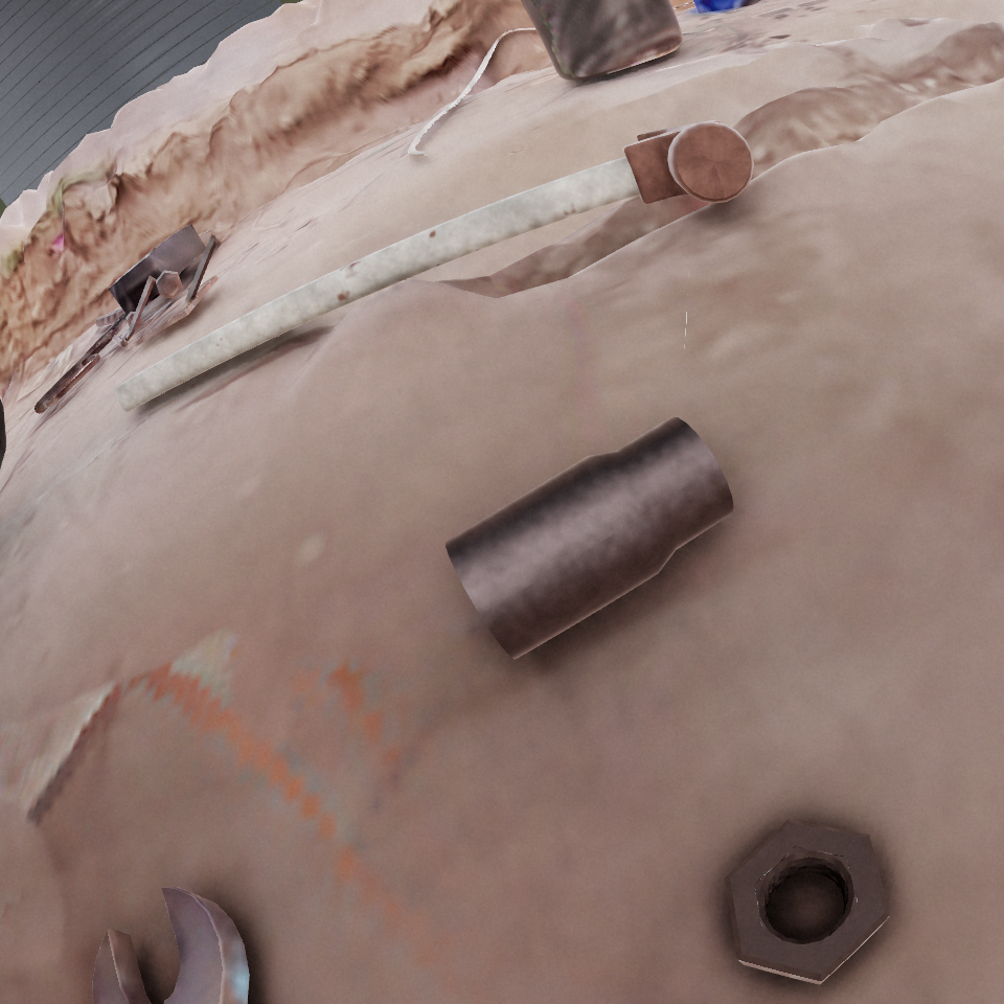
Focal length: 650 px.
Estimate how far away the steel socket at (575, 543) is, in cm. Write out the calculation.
Actual span ~ 3.8 cm
Edge pixels: (473, 605), (715, 459)
Span in pixels = sqrt((715 - 473)**2 + (605 - 459)**2) = 283 px
Depth = focal length * actual span / span in pixels = 650 * 3.8 / 283 = 8.7 cm
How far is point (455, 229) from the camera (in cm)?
23.7
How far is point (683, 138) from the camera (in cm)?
16.7
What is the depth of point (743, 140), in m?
0.163
